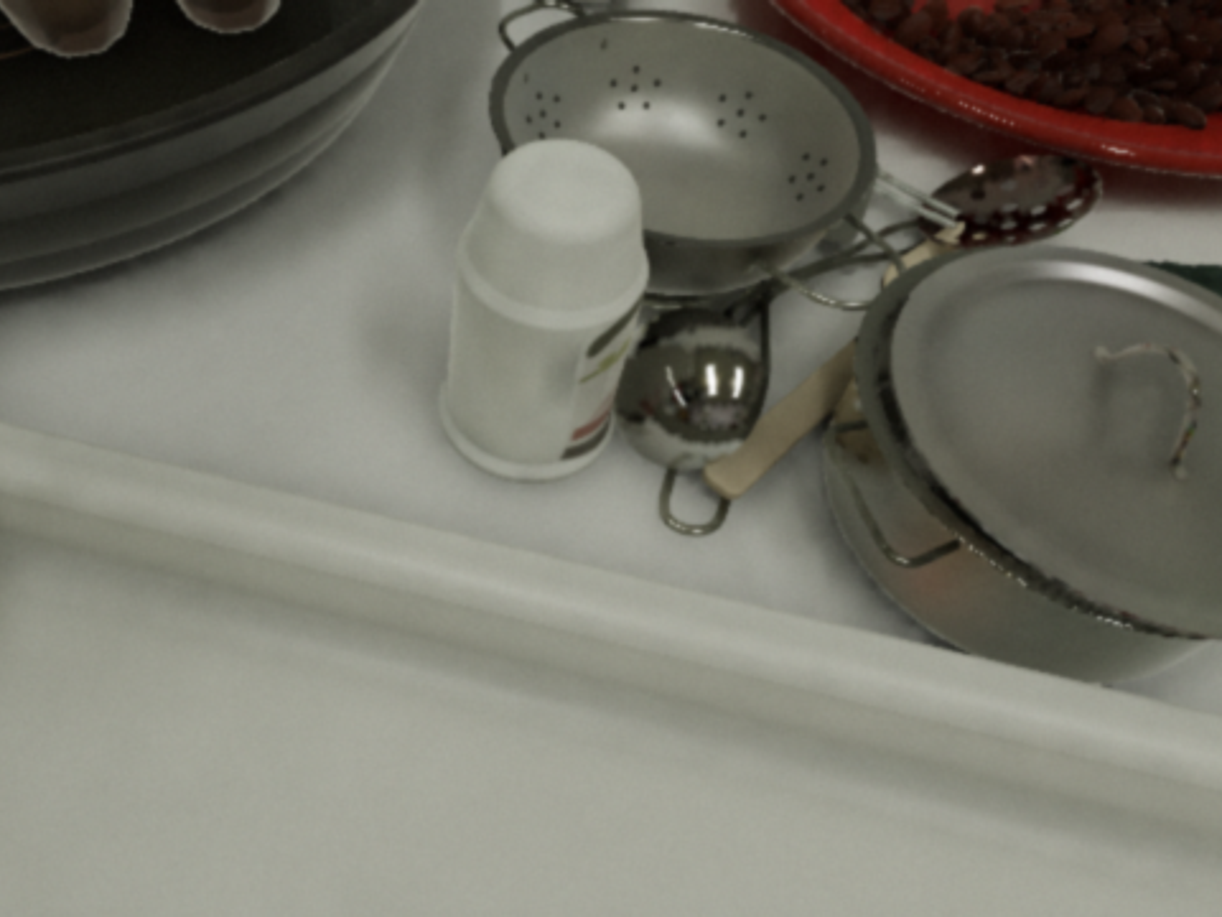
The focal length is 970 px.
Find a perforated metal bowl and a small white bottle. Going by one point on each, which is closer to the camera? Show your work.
Perforated metal bowl: pixel (795, 154), depth ~ 27.0 cm
Small white bottle: pixel (525, 332), depth ~ 18.6 cm
Compare the depths: 18.6 < 27.0
Closer: small white bottle
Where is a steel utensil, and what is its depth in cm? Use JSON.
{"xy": [1022, 212], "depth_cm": 27.9}
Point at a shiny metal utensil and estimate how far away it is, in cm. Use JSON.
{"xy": [709, 380], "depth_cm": 21.4}
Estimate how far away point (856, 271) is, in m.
0.275
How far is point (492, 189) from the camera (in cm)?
17.9
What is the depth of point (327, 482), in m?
0.220
